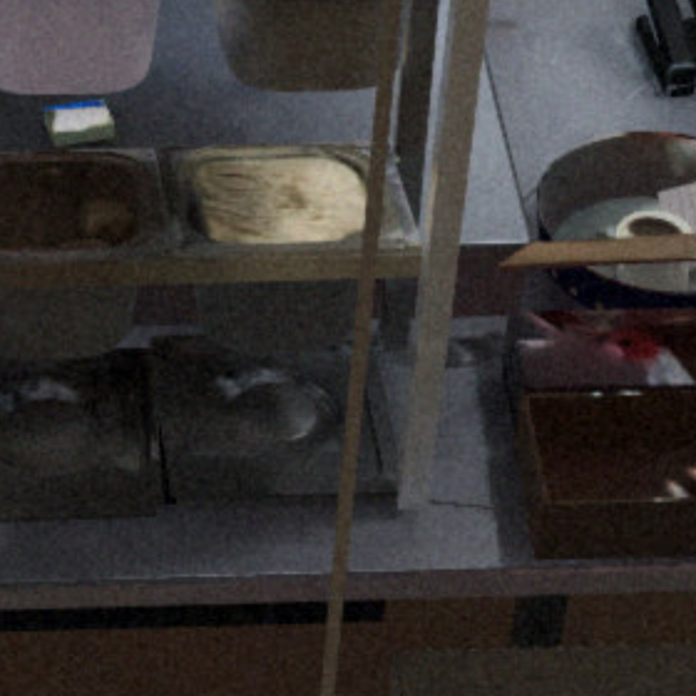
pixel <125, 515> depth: 2.15 metres
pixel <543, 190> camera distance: 2.39 metres
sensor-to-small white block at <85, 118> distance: 2.36 metres
